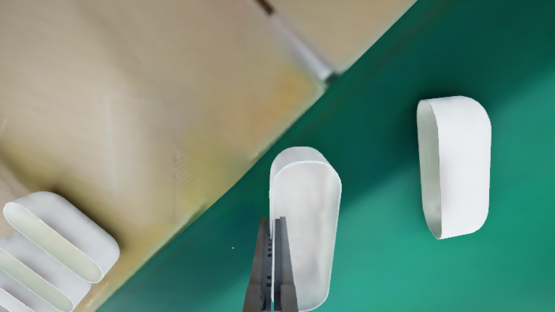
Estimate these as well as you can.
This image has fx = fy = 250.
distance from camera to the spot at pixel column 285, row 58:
176 millimeters
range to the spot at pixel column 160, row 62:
193 millimeters
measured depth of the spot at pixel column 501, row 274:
232 millimeters
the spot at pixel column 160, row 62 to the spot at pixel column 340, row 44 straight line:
134 millimeters
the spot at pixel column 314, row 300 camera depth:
168 millimeters
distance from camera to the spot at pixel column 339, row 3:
158 millimeters
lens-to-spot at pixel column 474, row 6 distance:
162 millimeters
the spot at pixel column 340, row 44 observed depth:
166 millimeters
